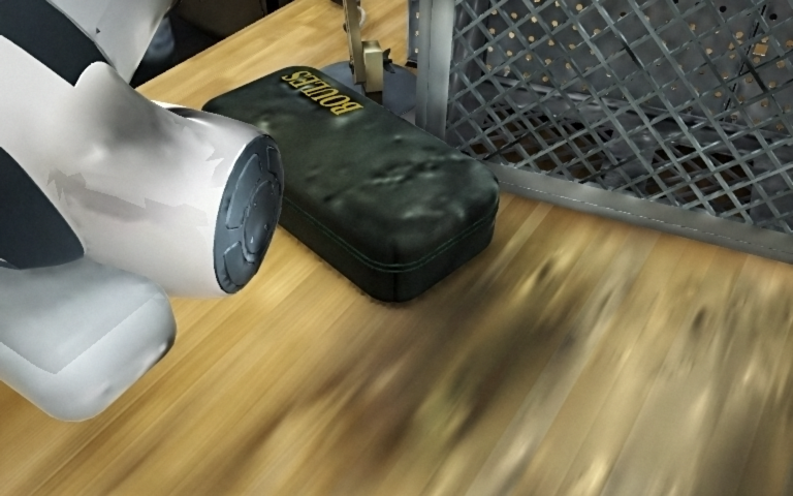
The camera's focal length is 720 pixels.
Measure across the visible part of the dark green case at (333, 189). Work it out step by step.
Physical span ≈ 16.5 cm
Edges: (296, 238), (394, 113)
Span in pixels = √((394 - 296)² + (238 - 113)²) = 159 px
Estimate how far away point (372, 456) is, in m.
0.535
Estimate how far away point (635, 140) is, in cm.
81.4
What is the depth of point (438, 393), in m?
0.577
